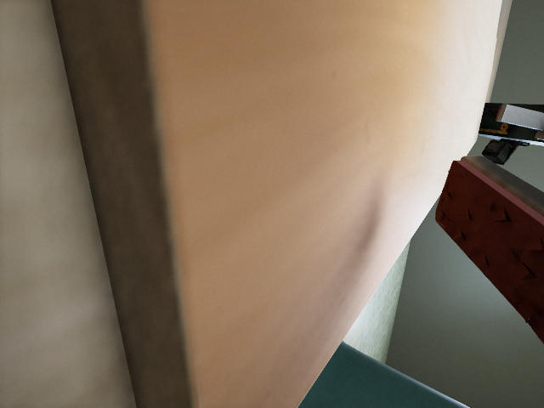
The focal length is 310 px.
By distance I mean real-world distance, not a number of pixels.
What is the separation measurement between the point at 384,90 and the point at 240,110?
0.167 ft

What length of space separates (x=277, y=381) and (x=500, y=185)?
0.185 feet

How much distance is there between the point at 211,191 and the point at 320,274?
0.037 m

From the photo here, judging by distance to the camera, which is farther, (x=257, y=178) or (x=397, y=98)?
(x=397, y=98)

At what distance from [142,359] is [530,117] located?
0.443 m

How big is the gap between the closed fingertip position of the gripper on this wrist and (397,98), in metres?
0.043

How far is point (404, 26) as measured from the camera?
75 mm

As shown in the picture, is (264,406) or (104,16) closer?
(104,16)

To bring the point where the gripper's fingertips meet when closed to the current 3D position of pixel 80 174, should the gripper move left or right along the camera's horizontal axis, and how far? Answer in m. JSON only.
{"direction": "left", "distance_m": 0.021}

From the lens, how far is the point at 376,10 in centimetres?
6.0

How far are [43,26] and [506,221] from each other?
0.073m

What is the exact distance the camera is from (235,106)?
3.4 cm

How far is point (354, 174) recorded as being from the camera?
0.224 feet

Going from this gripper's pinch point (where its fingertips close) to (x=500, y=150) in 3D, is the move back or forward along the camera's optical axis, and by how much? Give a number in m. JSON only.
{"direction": "forward", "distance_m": 0.329}

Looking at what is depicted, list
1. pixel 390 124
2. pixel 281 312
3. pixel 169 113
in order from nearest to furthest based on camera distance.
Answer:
pixel 169 113
pixel 281 312
pixel 390 124

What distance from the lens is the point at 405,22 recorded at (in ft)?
0.247

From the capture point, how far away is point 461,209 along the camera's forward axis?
6.9 centimetres

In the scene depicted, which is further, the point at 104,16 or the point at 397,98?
the point at 397,98

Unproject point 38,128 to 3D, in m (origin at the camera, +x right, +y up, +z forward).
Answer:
(-0.025, 0.008, 0.033)

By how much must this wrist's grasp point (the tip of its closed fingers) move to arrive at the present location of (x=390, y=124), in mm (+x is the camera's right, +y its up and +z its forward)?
(33, 18, 6)

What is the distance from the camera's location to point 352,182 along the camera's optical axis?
0.068 metres

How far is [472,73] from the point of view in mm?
214

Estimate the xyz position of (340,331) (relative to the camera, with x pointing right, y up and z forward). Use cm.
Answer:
(1.8, -3.3, 8.3)

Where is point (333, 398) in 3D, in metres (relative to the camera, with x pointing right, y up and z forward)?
(0.056, -0.178, 0.289)

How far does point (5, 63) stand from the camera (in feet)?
0.099

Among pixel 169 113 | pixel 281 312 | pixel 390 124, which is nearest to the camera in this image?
pixel 169 113

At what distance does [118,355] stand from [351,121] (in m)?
0.056
